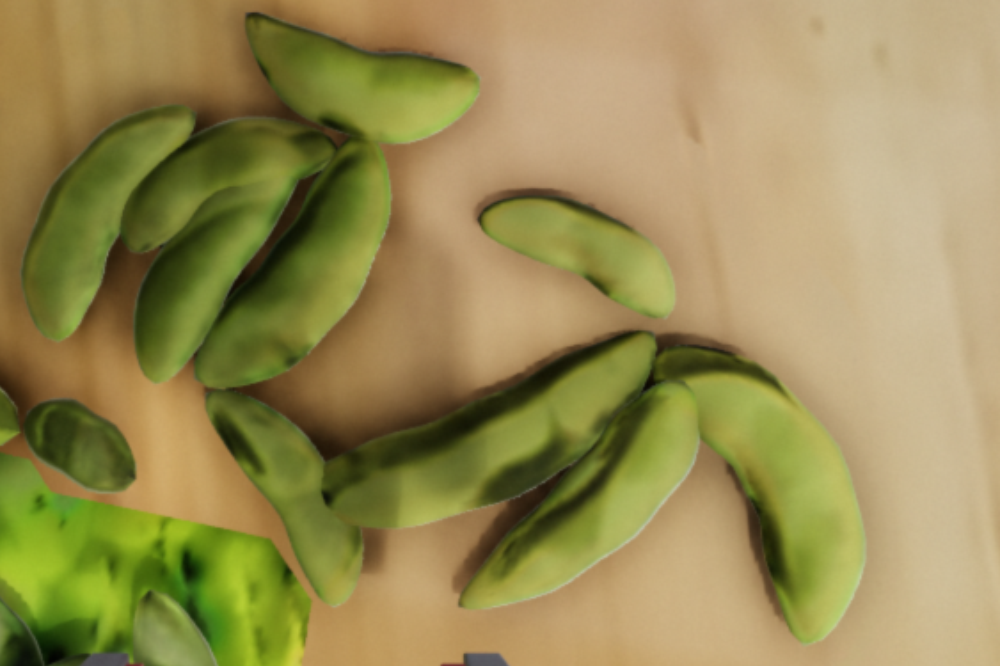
(1) Whats the length of the loose edamame pod near (537, 560)
a. 1 cm
b. 3 cm
c. 2 cm
d. 5 cm
Solution: d
